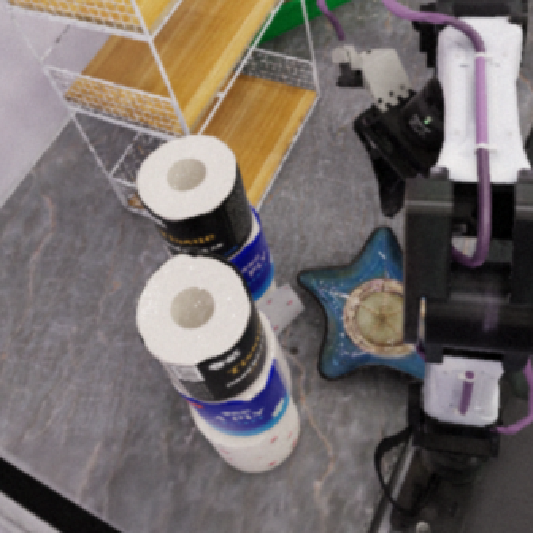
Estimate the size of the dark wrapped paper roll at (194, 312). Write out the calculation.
Physical size ≈ 14.3 cm
Edges: (168, 259), (237, 398)
Apparent size = √((237 − 168)² + (398 − 259)²) = 155 px
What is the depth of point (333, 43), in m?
1.201
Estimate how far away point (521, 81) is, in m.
1.070
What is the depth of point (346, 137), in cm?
108.2
